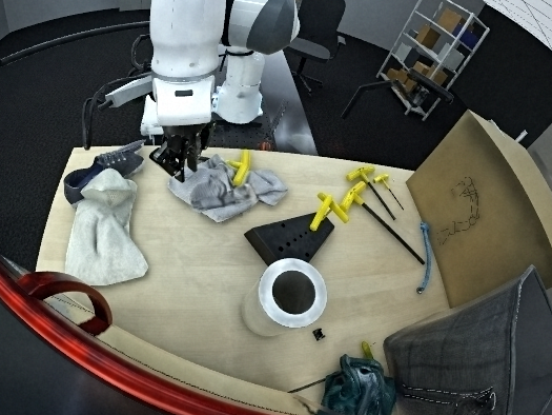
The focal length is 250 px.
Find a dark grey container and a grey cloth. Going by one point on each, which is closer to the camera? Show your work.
Dark grey container: pixel (469, 356), depth ≈ 25.7 cm
Grey cloth: pixel (222, 203), depth ≈ 55.7 cm
Compare the depths: 25.7 < 55.7
Closer to the camera: dark grey container
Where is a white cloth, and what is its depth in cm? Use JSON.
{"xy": [100, 250], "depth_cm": 41.4}
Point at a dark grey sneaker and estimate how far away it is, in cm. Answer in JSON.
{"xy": [130, 168], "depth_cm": 51.7}
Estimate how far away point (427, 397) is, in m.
0.296
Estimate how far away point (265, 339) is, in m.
0.434
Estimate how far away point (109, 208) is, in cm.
45.5
